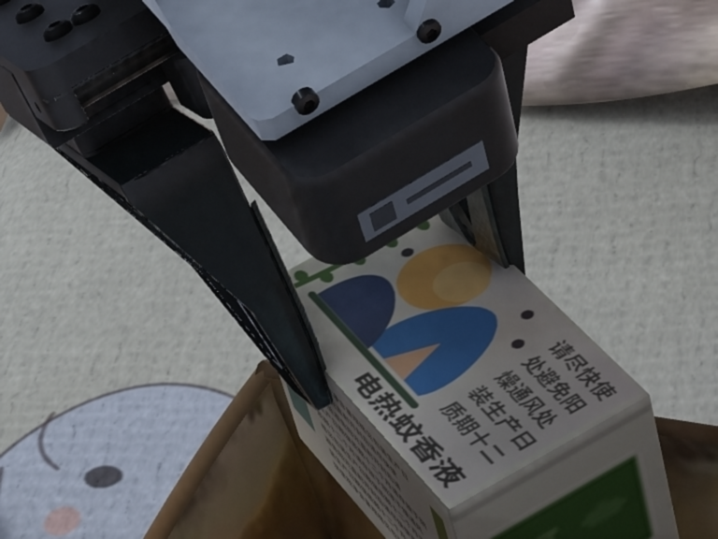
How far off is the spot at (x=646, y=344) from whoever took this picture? 95.2 centimetres
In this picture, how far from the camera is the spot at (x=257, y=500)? 62.8 centimetres
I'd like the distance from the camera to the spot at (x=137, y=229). 105.7 centimetres
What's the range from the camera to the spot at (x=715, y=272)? 97.6 centimetres
